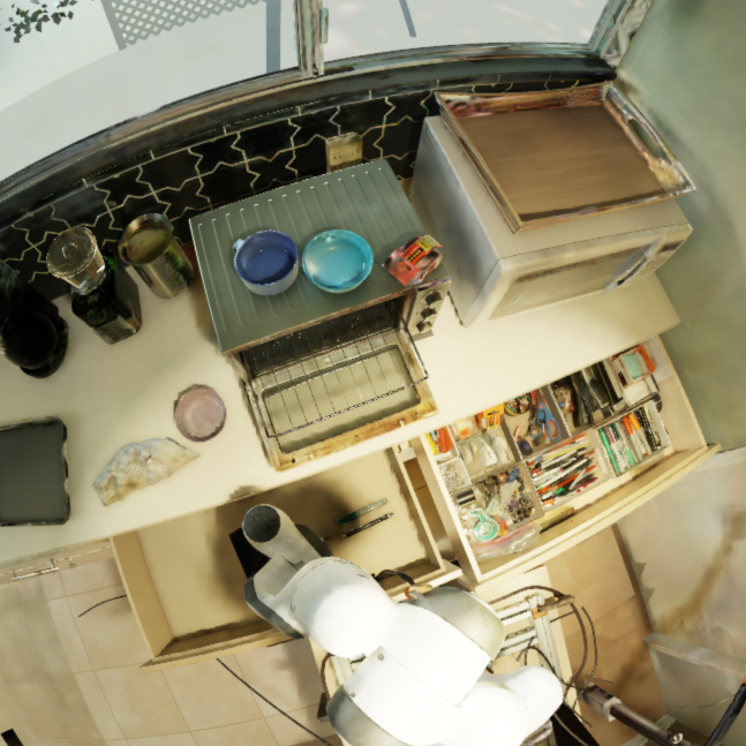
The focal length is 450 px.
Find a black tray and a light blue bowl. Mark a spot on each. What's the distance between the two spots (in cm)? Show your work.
Black tray: pixel (8, 487), depth ≈ 80.7 cm
Light blue bowl: pixel (347, 262), depth ≈ 77.4 cm
Difference across the image ≈ 99.6 cm
Depth difference = 80.7 - 77.4 = 3.3 cm
Distance = √(difference across the image² + depth difference²) = √(99.6² + 3.3²) = 99.7 cm
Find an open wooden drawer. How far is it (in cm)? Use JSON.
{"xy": [684, 436], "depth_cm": 113.9}
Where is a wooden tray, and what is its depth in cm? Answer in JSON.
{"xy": [552, 163], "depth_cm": 83.7}
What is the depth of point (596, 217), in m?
0.804
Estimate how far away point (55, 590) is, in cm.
149.1
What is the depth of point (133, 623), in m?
1.505
